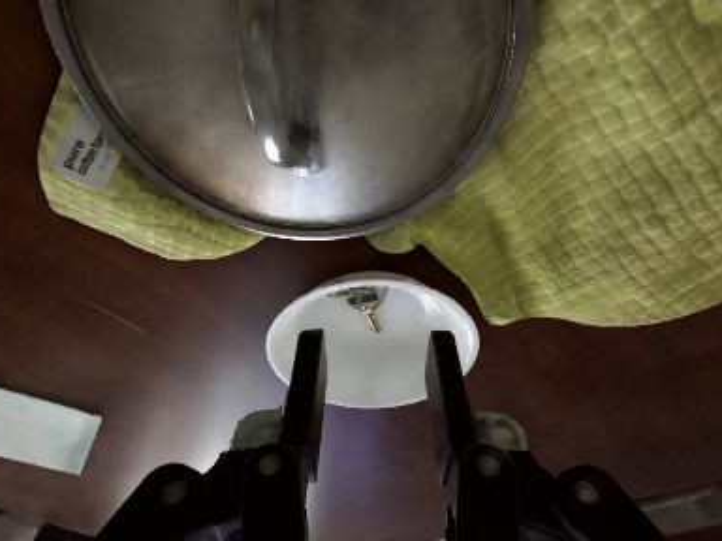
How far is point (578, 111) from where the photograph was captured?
0.705ft

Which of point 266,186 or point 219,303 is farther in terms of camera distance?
point 219,303

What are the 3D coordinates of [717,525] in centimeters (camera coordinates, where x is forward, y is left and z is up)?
(85.1, -64.6, -46.3)

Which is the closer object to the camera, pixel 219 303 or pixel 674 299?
pixel 674 299

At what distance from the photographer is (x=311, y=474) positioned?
4.58 inches

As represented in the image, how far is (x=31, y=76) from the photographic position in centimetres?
21.8

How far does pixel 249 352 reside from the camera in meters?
0.363

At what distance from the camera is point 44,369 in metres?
0.378

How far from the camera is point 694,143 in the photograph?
0.678 feet

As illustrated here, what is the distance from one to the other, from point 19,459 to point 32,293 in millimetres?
274

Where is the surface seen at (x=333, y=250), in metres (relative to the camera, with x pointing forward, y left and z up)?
(0.292, 0.017, 0.012)

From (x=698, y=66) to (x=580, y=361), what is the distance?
24.6 cm

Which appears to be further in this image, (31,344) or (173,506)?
(31,344)

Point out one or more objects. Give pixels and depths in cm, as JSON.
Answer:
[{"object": "key", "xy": [361, 299], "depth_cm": 31.3}]

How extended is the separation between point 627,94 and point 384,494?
1.650 ft

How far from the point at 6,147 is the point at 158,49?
0.115 m

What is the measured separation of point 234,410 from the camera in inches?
16.66

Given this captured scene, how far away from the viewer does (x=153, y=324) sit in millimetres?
340
